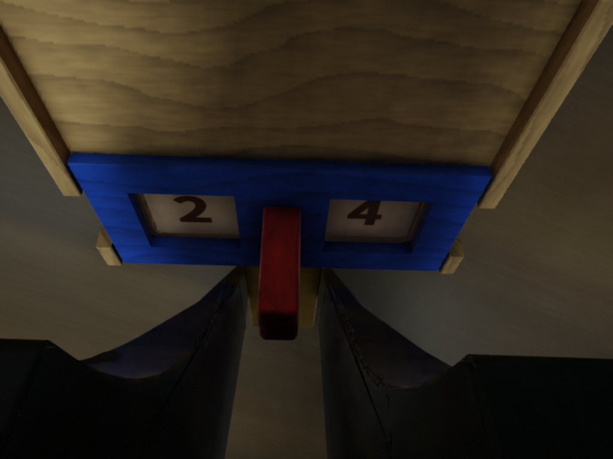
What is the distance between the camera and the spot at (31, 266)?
around 228 millimeters
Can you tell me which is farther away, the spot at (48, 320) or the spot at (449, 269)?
the spot at (48, 320)
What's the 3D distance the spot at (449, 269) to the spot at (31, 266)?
around 193 millimeters
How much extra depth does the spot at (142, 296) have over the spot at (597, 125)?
around 41 millimeters
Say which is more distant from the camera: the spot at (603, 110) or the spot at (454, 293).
the spot at (454, 293)
